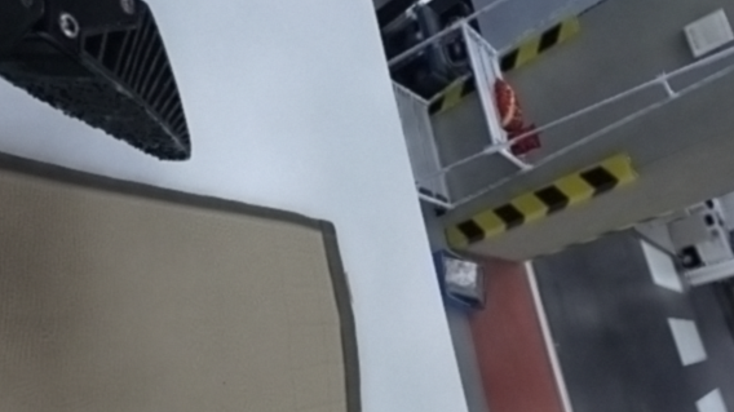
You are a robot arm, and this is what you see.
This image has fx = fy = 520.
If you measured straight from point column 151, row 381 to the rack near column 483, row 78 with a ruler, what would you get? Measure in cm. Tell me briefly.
About 193.5 cm.
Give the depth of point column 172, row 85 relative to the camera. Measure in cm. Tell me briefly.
Estimated at 16.7 cm.
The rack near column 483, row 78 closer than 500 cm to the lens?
yes
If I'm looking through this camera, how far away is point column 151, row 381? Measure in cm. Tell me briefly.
Point column 151, row 381 sits about 27.0 cm away.
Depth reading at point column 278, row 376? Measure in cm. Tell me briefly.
It's 33.0 cm away.
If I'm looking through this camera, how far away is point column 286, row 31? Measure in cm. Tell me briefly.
The depth is 51.0 cm.
